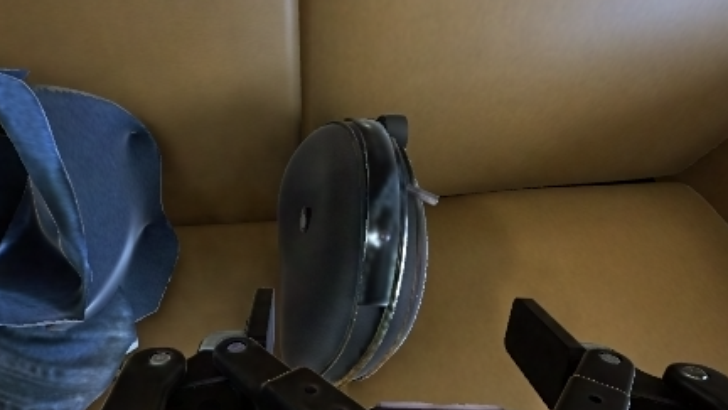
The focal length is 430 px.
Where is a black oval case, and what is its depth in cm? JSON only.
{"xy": [336, 272], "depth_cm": 31.7}
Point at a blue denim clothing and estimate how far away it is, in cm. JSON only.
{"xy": [2, 280], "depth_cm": 29.8}
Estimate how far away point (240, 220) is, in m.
0.57
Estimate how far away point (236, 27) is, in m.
0.36
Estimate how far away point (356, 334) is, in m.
0.34
